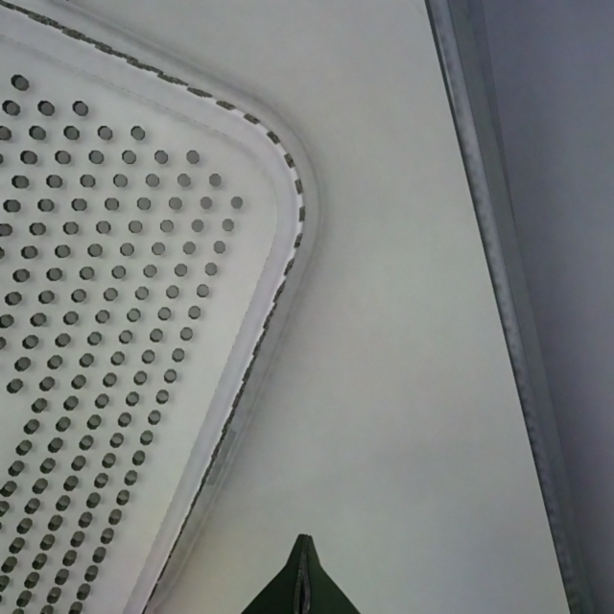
Input: Is pixel [528, 300] leftward or rightward of the gripper? Tell me briefly.
Output: Should be right.
Input: How far back from the lens is pixel [528, 300]? Tell me briefly.
Output: I'd estimate 33.4 centimetres.
Input: Along the direction of approach, how far does pixel [182, 68] lie ahead of the tips? Tell me briefly.
Output: 4.9 centimetres along the approach axis.
Input: Please say whether pixel [336, 54] lies to the right of the robot's hand. Reply YES or NO.
Output: YES
